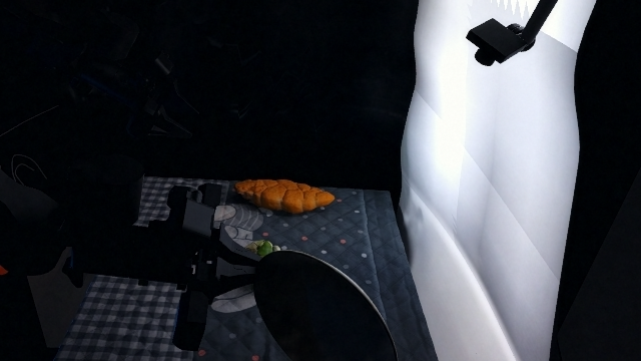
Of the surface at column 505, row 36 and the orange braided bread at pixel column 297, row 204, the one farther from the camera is the orange braided bread at pixel column 297, row 204.
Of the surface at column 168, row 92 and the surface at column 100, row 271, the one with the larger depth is the surface at column 168, row 92.
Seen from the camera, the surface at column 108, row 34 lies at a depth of 0.802 m.
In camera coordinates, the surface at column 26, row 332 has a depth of 1.295 m.
